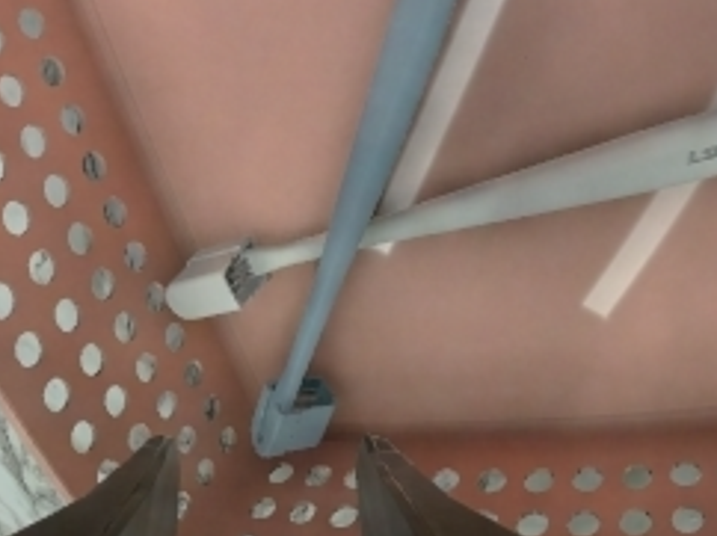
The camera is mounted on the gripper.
the white toothbrush at (709, 140) camera range (cm) ... 13.1
the point at (573, 69) camera range (cm) ... 14.2
the light blue toothbrush at (395, 78) camera range (cm) ... 14.1
the point at (345, 490) camera range (cm) ... 20.3
the point at (25, 466) camera range (cm) ... 34.2
the point at (277, 371) camera range (cm) ... 22.3
